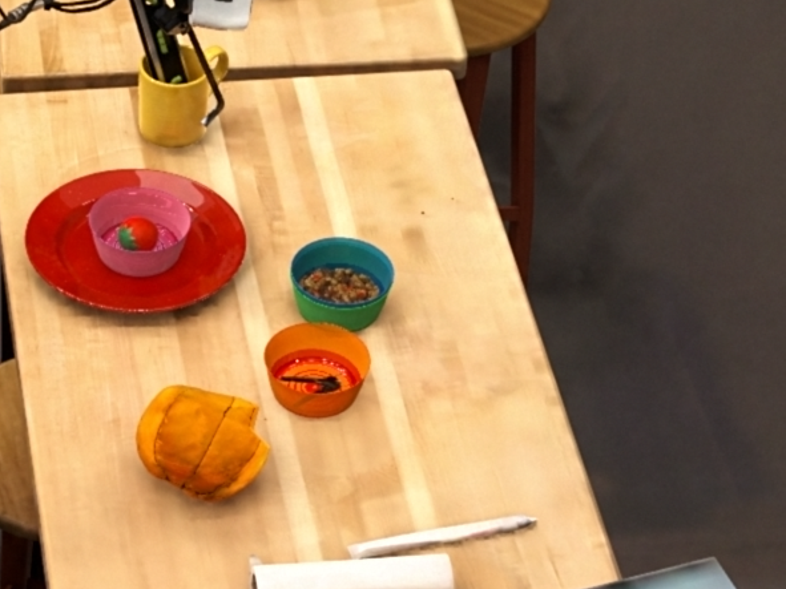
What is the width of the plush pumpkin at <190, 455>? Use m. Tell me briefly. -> About 0.14 meters across.
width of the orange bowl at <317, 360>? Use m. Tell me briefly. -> I'd say 0.11 meters.
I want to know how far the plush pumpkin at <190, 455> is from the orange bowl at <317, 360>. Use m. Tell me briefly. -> Around 0.30 meters, point to point.
